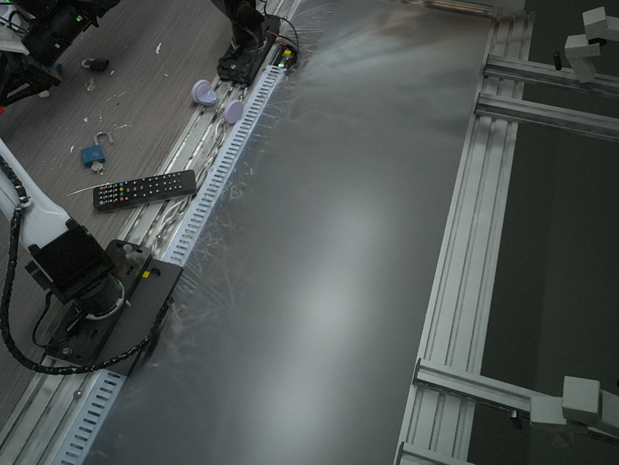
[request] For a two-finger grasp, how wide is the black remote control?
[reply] 4.6cm
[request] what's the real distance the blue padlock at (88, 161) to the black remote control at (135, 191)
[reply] 12.7cm
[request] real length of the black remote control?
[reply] 17.4cm
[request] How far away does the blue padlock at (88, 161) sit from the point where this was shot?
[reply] 96.5cm
